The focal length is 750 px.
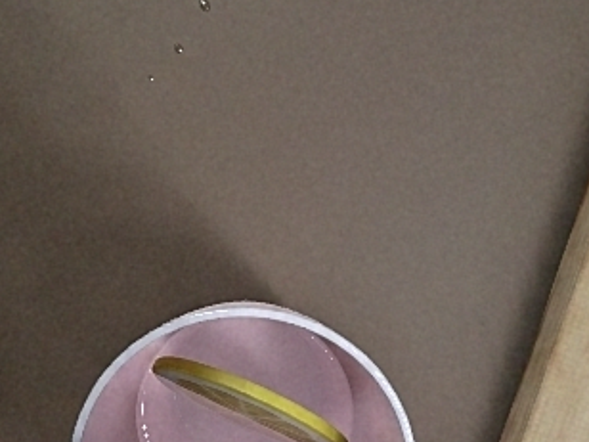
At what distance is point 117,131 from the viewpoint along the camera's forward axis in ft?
0.772

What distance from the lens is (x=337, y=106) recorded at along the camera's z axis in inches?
9.40

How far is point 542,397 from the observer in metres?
0.228

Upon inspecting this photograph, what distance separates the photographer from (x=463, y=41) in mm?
240

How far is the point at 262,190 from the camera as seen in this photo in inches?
9.38

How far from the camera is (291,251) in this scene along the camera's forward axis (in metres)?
0.239

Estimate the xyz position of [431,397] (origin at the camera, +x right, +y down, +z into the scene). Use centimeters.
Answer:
(4.5, 5.8, 24.3)

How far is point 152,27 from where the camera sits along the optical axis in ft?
0.771

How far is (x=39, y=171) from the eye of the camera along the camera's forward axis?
0.768ft

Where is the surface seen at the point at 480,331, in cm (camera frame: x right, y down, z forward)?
(6.0, 3.6, 24.3)

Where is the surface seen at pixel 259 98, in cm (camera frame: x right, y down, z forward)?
(-1.1, -3.6, 23.7)

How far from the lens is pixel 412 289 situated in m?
0.242
